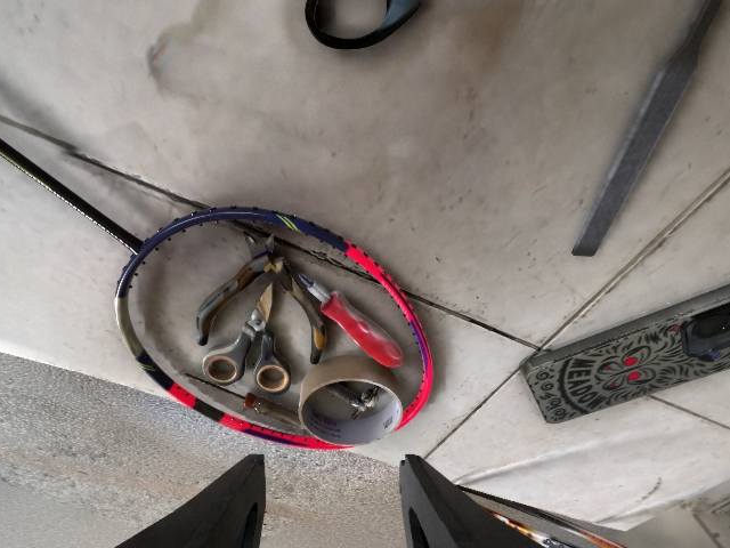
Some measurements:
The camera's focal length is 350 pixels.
Which has more distance from the camera: the grey phone at (675, 356) or the red handled screwdriver at (361, 323)? Tell me briefly.
My answer is the grey phone.
depth check: the metal file at (683, 58) vs the surface at (19, 311), which is farther
Tell me briefly.
The surface at (19, 311).
How far off is the masking tape roll at (335, 435) from whoever took this picture? Tell me briefly.
I'd say 0.298 m.
what is distance of the surface at (23, 324) to the camera
Tell me briefly.
0.239 m, roughly.
0.088 m — is the surface at (238, 61) closer than that to the camera?
No
Tell me the distance from the camera to the surface at (434, 16). Tell me briefly.
Looks like 0.165 m.
Which is farther from the spot the photo was taken from, the surface at (330, 482) or the surface at (108, 264)? Tell me briefly.
The surface at (330, 482) is the more distant one.
